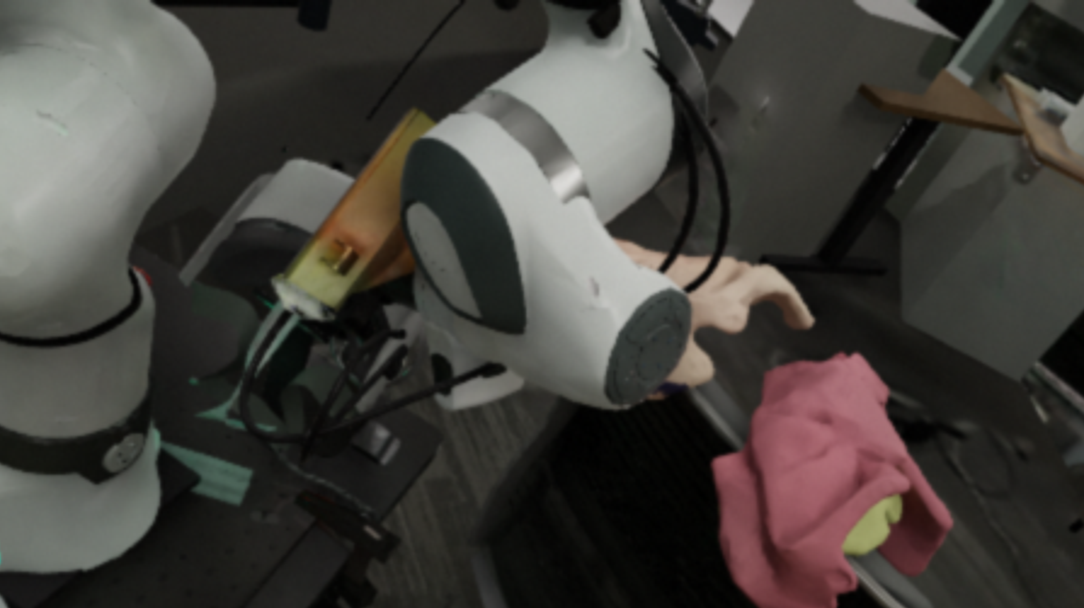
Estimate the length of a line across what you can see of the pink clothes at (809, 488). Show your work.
Real span: about 13.8 cm
Opposite edges: (718, 533), (902, 443)
Span in the image = sqrt((902 - 718)^2 + (533 - 443)^2) = 205 px
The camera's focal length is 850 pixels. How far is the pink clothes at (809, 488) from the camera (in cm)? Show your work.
Depth = focal length * real span / span in the image = 850 * 13.8 / 205 = 57.2 cm
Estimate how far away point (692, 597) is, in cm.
91.7
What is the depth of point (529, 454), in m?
1.116
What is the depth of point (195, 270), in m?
0.714
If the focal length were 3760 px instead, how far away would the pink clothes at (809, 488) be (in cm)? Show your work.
Depth = focal length * real span / span in the image = 3760 * 13.8 / 205 = 253.1 cm
